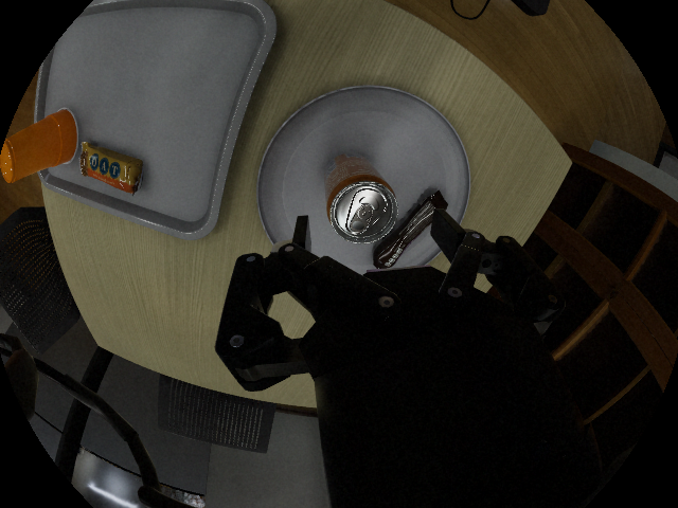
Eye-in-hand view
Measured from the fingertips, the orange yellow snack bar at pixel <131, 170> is 0.287 metres away.
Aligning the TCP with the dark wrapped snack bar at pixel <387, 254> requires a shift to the right.
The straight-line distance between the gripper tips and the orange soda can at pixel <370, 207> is 0.015 metres.
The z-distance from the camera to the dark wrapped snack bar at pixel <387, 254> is 0.311 metres.
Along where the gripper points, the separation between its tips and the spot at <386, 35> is 0.118 metres.
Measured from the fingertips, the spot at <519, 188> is 0.293 metres away.
